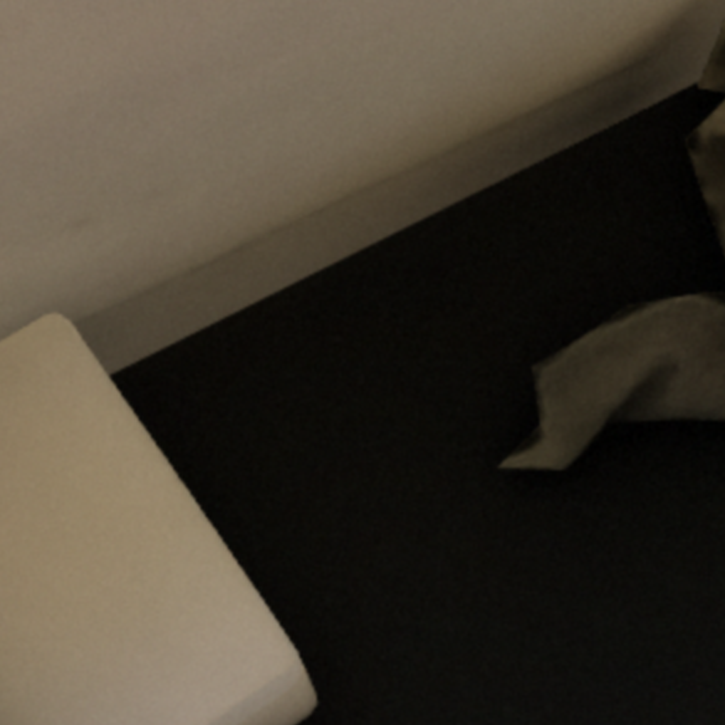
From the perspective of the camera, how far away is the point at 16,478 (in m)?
0.822

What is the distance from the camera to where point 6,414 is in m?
0.829

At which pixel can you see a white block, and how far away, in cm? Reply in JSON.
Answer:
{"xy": [35, 674], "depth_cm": 80.3}

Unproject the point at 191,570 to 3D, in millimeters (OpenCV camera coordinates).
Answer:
(-45, 54, 810)

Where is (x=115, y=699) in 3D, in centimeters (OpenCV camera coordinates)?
(-6.4, 8.7, 79.9)

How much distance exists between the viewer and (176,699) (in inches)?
31.41

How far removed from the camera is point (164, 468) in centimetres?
82.3

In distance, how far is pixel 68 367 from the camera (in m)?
0.833

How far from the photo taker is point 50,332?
0.837 m

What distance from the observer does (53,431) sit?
0.827 metres

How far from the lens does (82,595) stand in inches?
31.89
